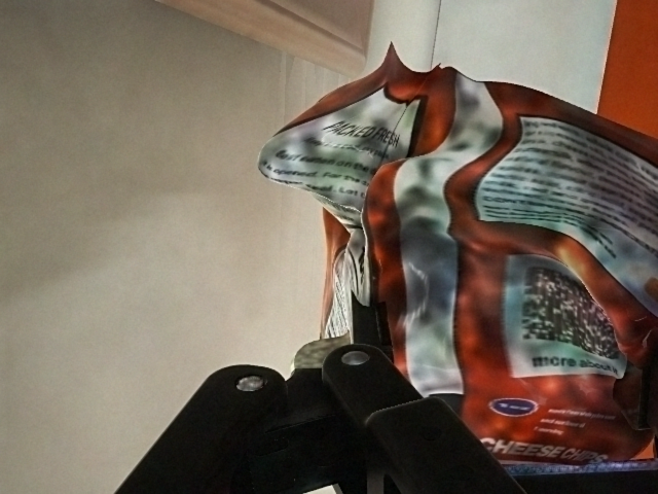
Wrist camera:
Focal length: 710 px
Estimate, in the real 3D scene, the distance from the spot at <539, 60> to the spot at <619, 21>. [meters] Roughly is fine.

0.05

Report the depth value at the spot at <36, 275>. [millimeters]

164

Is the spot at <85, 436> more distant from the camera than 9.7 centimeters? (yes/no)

yes

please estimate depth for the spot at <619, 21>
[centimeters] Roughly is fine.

42

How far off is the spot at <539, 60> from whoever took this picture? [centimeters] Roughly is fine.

42

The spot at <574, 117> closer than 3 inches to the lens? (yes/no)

no

